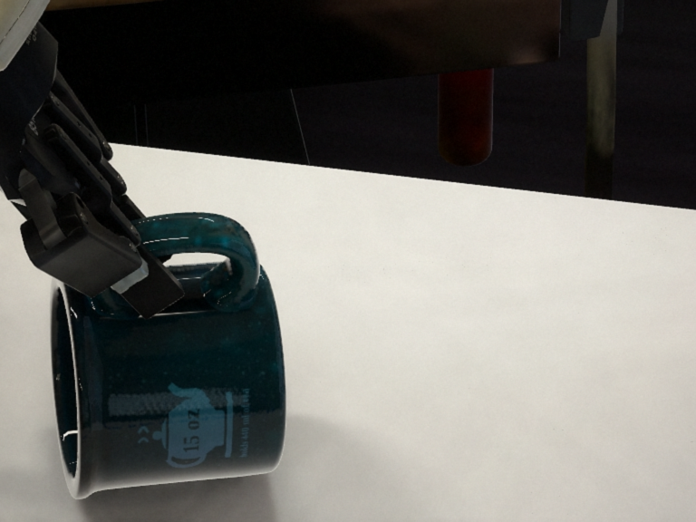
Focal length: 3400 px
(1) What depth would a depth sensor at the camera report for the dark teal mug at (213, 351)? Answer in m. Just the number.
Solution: 1.47
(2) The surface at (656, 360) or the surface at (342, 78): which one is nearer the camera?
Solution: surface at (656, 360)
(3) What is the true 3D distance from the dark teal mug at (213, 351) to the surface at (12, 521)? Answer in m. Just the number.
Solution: 0.13
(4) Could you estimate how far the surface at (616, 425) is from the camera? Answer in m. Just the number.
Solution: 1.57
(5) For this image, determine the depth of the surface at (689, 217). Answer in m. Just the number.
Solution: 1.70
